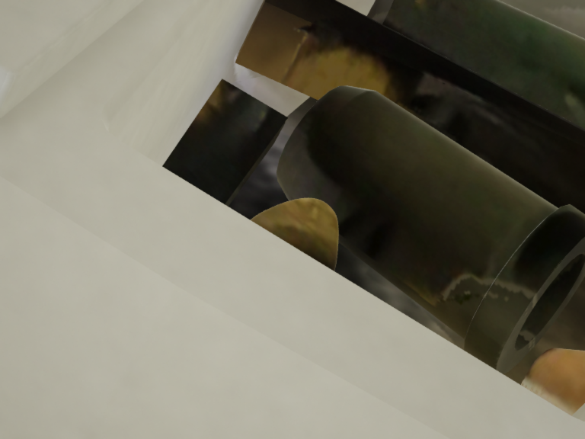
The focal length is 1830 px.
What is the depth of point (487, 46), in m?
0.67
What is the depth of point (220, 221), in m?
0.46
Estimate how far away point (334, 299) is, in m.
0.46
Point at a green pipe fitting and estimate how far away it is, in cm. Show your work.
Location: (500, 256)
Edges: (291, 133), (564, 307)
Size in the image = sqrt((564 - 291)^2 + (307 - 133)^2) = 324 px
Real size: about 10.2 cm
Distance = focal length * real size / size in the image = 1830 * 10.2 / 324 = 57.6 cm
